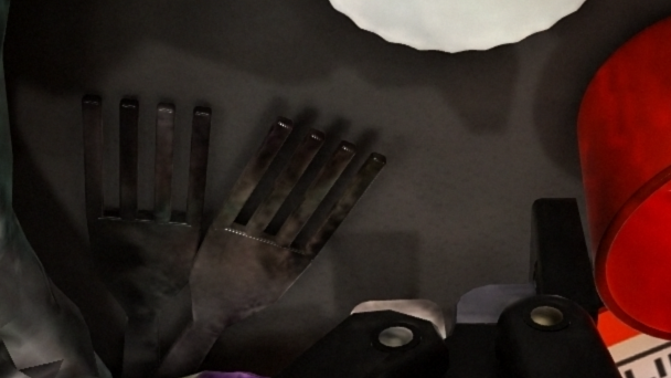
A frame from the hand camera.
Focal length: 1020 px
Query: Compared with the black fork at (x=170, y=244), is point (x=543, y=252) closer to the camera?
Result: yep
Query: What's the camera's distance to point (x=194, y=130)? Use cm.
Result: approx. 19.0 cm
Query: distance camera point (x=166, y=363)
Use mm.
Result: approx. 237 mm
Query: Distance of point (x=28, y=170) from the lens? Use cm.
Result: approx. 20.0 cm
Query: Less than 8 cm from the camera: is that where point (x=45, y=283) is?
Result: nope
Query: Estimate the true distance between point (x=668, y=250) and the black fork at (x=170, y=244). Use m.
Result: approx. 0.100 m
